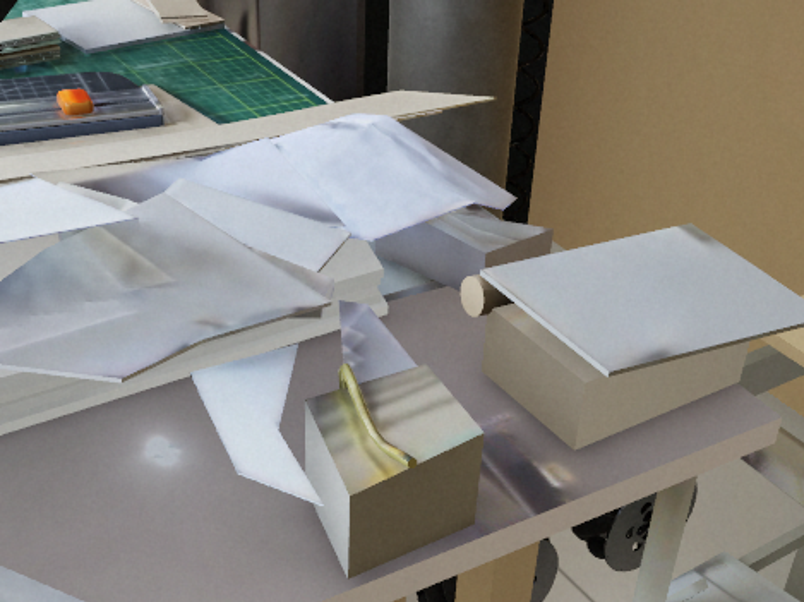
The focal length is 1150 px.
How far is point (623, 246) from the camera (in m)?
0.662
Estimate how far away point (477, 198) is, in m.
0.678
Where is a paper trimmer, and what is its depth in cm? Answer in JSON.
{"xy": [126, 102], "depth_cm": 82.6}
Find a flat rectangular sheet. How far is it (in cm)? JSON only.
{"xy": [643, 342], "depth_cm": 57.6}
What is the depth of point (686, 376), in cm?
62.3
